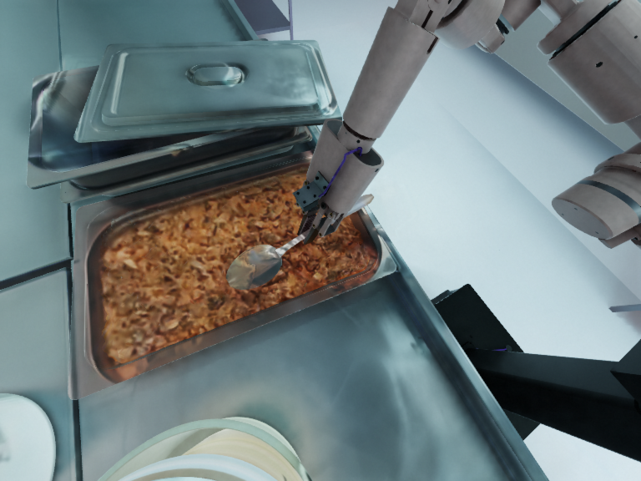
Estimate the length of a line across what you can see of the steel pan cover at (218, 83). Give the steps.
Actual span ~ 51.0 cm
Endpoints: (89, 93), (328, 76)
Span in pixels = sqrt((328 - 89)**2 + (93 - 76)**2) = 240 px
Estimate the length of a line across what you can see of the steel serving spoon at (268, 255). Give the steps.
Actual span ~ 6.0 cm
Endpoints: (263, 244), (277, 273)
Span in pixels = sqrt((277 - 263)**2 + (273 - 244)**2) = 32 px
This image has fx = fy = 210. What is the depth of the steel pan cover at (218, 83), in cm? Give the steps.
Depth = focal length * actual span / span in pixels = 210 * 51.0 / 240 = 44.6 cm
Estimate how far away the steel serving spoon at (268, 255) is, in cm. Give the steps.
Depth = focal length * actual span / span in pixels = 210 * 6.0 / 32 = 39.4 cm
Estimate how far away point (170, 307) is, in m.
0.37
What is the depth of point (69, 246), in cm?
43.8
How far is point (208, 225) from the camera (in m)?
0.43
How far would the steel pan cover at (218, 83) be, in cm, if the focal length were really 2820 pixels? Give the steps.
Depth = focal length * actual span / span in pixels = 2820 * 51.0 / 240 = 599.2 cm
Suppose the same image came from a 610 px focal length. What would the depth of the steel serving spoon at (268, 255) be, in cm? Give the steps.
Depth = focal length * actual span / span in pixels = 610 * 6.0 / 32 = 114.4 cm
